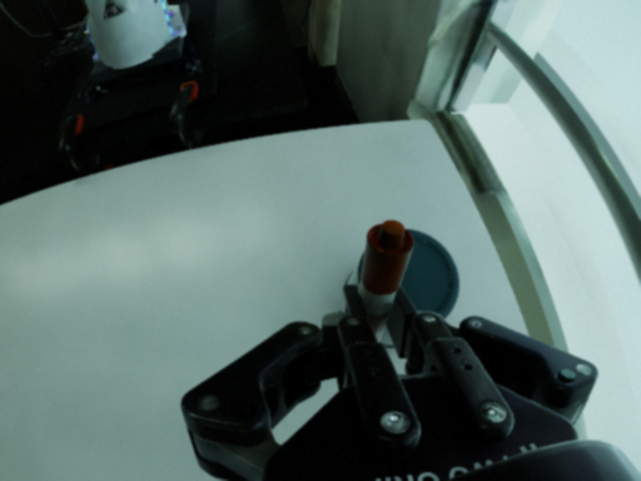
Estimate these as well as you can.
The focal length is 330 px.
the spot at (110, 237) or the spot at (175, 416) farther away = the spot at (110, 237)
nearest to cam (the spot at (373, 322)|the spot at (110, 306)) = the spot at (373, 322)
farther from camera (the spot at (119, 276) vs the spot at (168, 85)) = the spot at (168, 85)
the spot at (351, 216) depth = 407 mm
